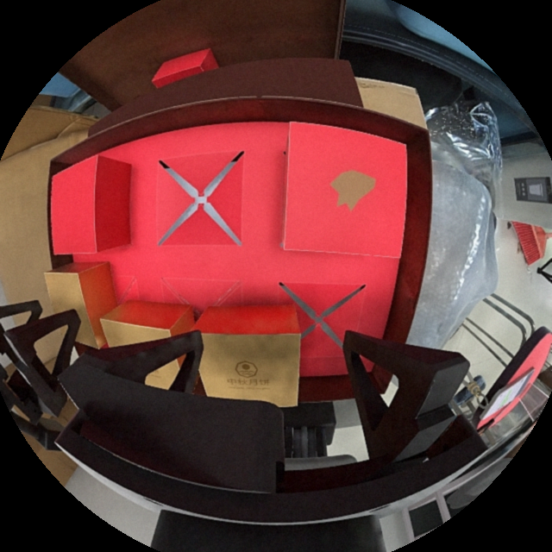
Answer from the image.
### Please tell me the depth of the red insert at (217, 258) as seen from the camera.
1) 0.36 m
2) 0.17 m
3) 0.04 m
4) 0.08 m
2

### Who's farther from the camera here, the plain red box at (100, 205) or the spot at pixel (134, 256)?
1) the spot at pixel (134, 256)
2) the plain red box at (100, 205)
1

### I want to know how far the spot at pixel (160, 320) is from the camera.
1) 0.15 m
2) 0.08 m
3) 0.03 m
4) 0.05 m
1

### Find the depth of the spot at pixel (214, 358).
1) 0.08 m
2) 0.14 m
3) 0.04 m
2

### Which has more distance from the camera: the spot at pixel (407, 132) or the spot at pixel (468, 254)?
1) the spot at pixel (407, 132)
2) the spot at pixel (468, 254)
2

